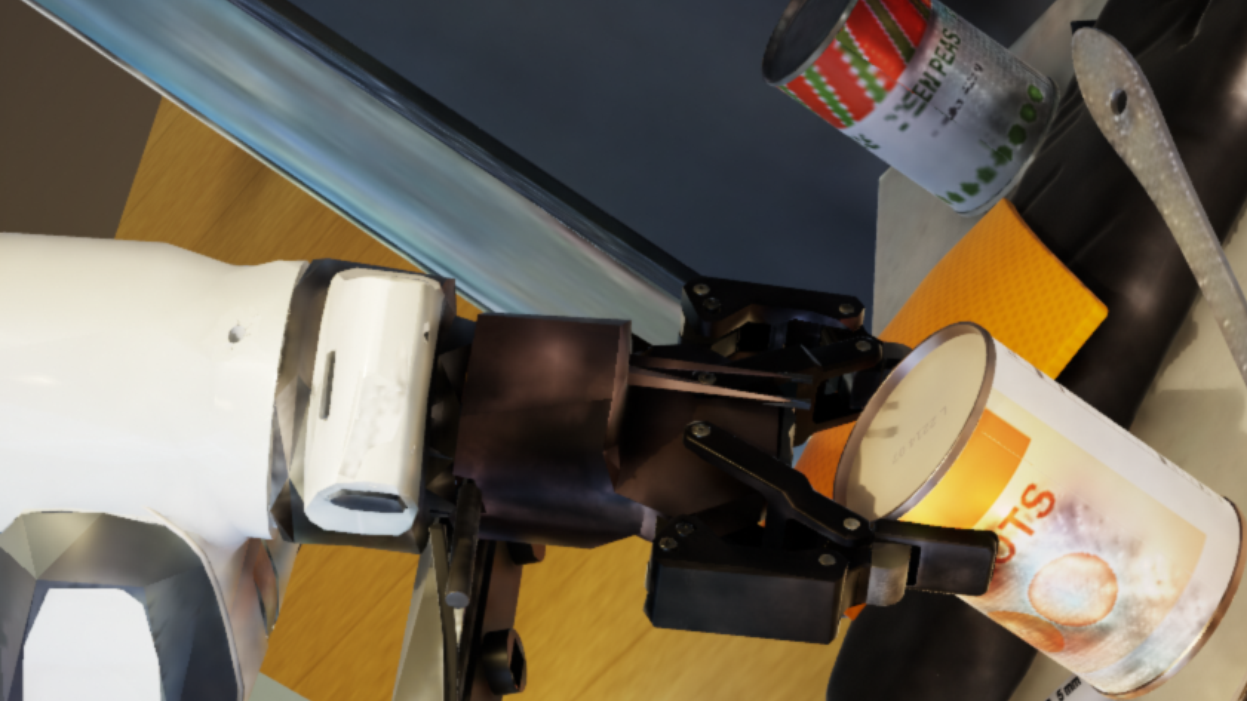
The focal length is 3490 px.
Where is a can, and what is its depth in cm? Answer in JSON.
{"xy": [1154, 587], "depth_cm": 107.6}
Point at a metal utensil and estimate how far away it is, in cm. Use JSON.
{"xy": [1148, 163], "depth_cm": 97.0}
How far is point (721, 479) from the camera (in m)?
1.07
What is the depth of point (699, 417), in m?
1.08
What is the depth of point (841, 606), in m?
1.05
